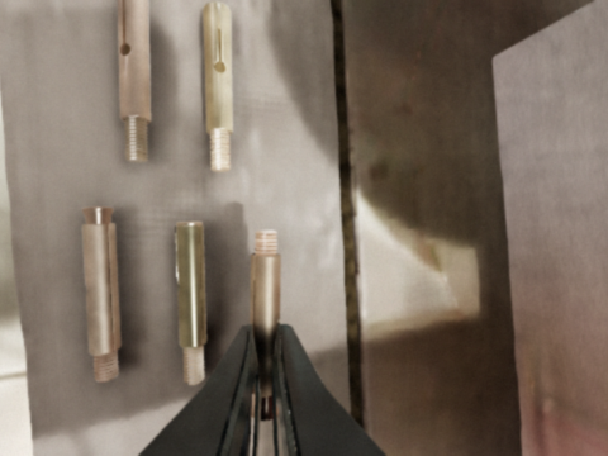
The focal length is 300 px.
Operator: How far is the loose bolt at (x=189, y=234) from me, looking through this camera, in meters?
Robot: About 0.104 m from the camera.
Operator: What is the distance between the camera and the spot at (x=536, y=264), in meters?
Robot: Looks like 0.153 m.
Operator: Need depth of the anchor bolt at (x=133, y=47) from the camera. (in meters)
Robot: About 0.097 m from the camera.
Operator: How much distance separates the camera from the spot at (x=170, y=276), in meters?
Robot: Close to 0.112 m.
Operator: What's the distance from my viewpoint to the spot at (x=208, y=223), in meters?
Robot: Its depth is about 0.116 m.
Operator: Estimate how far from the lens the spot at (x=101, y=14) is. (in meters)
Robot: The camera is 0.102 m from the spot at (x=101, y=14).
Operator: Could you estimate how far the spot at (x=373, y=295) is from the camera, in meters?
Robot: Somewhere near 0.142 m.
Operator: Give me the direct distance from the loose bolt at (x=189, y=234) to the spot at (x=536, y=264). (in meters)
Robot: It comes to 0.156 m.
